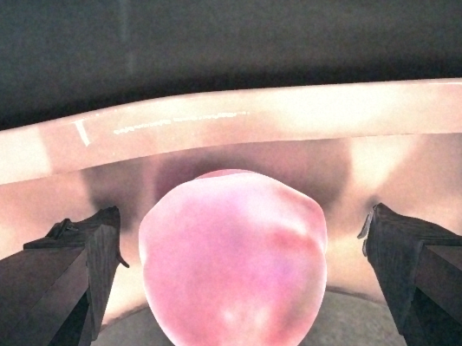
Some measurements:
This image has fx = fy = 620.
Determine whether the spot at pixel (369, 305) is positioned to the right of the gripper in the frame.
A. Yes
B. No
A
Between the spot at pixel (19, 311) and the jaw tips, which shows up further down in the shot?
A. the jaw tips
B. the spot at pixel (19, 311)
B
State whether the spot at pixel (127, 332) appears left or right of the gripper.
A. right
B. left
B
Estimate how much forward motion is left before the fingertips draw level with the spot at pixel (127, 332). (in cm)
0.6 centimetres
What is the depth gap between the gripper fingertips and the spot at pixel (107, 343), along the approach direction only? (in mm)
8 millimetres
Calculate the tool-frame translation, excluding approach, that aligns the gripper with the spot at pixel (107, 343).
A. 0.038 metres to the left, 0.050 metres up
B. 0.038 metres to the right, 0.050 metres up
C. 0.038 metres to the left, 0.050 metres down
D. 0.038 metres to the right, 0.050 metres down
C
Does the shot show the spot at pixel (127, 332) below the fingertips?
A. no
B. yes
B
